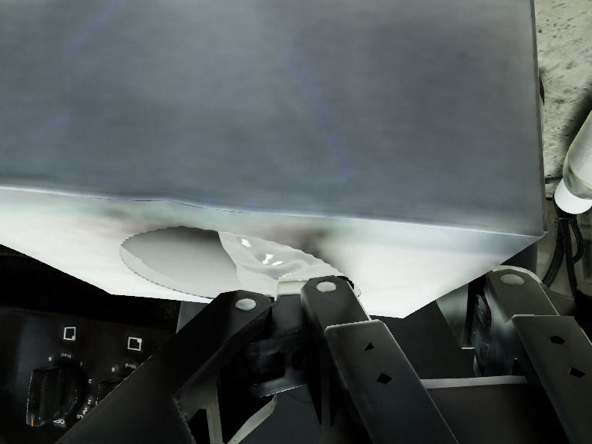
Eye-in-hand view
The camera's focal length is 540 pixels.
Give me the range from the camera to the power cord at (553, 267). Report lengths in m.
Approx. 0.563 m.
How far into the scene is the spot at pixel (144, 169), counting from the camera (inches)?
Approx. 3.7 in.
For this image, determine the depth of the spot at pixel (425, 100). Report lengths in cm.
Approx. 9.9 cm.
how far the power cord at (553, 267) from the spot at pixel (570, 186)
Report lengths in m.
Approx. 0.126 m.
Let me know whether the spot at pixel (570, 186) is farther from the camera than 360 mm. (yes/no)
Yes.
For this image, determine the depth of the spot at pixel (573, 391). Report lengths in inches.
Approx. 3.3 in.
